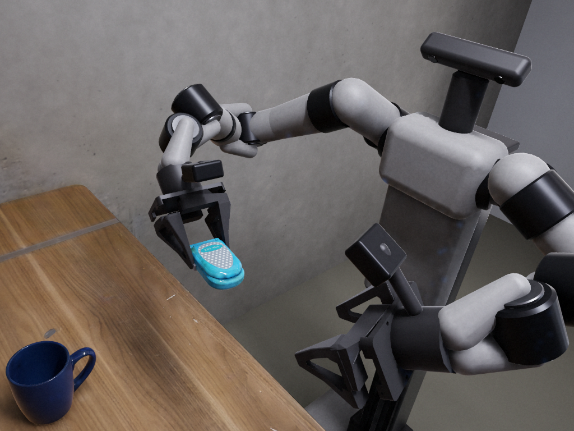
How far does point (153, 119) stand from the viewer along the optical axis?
1.385 meters

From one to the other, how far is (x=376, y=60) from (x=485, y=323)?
5.719 feet

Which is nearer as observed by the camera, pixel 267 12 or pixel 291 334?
pixel 267 12

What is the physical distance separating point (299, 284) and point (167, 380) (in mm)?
1585

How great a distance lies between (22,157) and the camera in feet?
3.901

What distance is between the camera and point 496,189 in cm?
66.6

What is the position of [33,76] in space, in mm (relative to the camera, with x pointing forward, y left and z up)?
(1117, 597, 328)

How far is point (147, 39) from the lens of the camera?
1.261 m

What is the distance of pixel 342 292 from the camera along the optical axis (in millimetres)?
2368

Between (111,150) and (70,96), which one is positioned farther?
(111,150)

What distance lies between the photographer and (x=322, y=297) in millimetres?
2325

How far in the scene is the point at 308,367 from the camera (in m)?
0.464

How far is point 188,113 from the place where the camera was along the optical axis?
28.61 inches

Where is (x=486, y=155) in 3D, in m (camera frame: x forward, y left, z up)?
(0.759, -0.319, 0.096)

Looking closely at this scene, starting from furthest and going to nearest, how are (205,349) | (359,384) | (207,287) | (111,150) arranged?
(207,287) > (111,150) > (205,349) > (359,384)

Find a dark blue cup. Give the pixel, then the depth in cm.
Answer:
(40, 374), 75.4 cm

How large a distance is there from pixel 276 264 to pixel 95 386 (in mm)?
1401

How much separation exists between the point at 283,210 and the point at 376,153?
1.970 ft

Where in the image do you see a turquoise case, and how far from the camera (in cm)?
(210, 252), 64.6 cm
